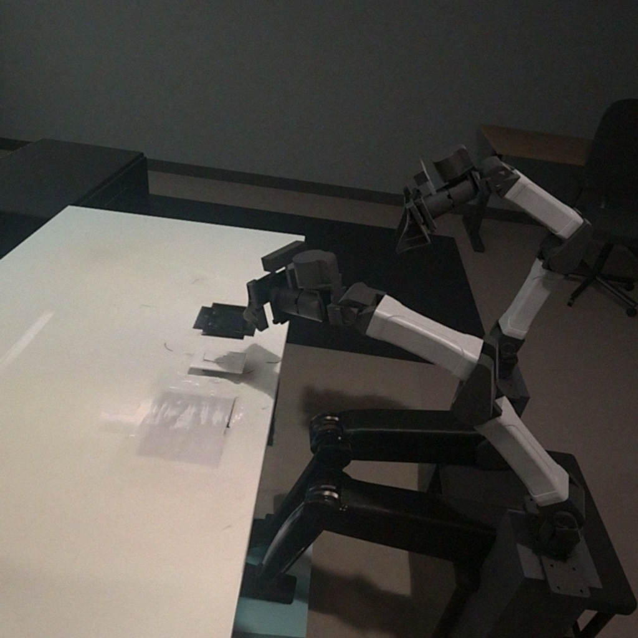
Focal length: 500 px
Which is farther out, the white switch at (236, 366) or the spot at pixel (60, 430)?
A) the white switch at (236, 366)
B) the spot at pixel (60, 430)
A)
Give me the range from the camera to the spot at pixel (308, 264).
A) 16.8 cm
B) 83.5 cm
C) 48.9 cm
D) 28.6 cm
B)
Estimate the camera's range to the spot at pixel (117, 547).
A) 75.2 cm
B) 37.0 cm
A)
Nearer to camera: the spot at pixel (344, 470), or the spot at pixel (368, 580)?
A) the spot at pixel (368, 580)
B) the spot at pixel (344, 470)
A)
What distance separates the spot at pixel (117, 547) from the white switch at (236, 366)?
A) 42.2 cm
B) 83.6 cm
A)
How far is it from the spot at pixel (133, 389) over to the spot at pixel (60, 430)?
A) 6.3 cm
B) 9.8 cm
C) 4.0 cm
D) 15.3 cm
D)
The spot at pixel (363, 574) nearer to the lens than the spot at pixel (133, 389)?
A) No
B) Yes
A)
